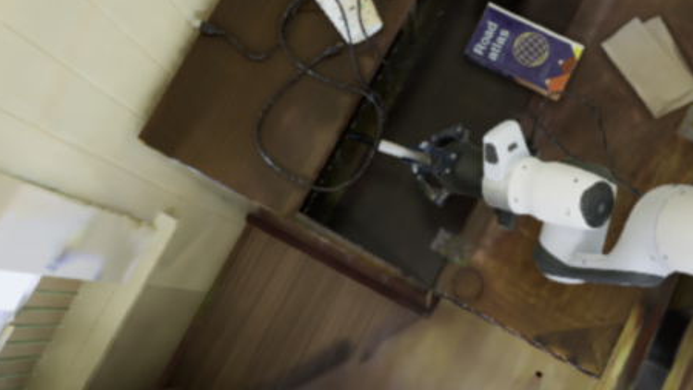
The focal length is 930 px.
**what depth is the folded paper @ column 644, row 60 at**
Somewhere near 1.67 metres.

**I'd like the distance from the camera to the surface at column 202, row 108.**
1.47 metres, roughly.

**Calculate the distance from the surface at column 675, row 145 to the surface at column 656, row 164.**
Close to 0.05 metres.

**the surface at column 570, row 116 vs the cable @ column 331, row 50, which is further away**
It's the surface at column 570, row 116.

